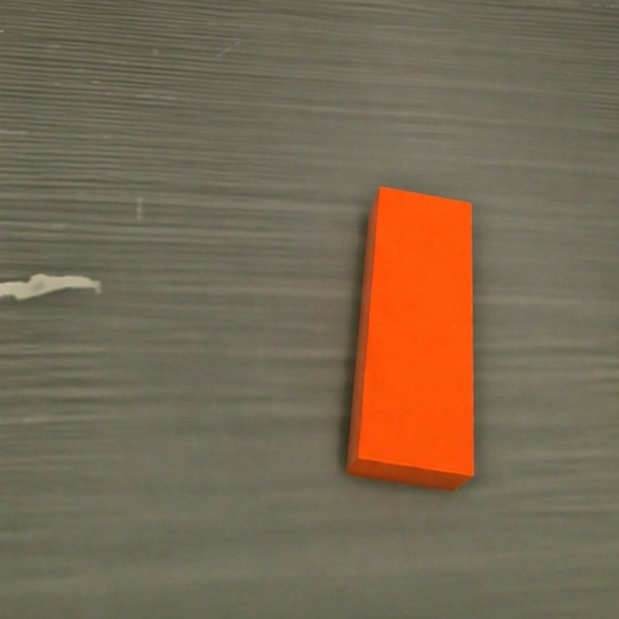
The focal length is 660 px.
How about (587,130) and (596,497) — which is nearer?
(596,497)

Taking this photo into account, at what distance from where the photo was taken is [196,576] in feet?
0.453

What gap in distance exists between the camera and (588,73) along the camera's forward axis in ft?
0.773

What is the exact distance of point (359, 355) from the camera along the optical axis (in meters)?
0.162

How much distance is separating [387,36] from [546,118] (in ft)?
0.204

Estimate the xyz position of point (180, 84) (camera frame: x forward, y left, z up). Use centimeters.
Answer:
(20.6, 4.1, 7.1)

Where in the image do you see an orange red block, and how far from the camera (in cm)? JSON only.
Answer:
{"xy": [399, 337], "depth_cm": 15.7}

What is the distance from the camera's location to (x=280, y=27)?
22.5 cm

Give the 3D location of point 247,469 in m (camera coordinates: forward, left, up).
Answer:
(0.151, 0.014, -0.037)

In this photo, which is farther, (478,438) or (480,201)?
(480,201)

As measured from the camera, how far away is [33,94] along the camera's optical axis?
19.6cm

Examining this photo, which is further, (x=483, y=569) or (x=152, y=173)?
(x=152, y=173)

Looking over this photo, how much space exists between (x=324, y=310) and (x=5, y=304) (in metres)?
0.080

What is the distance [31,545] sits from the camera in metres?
0.137

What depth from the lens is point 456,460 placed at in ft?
0.471

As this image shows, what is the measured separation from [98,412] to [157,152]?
0.263ft

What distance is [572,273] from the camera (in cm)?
19.1

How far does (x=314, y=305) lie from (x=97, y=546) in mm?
77
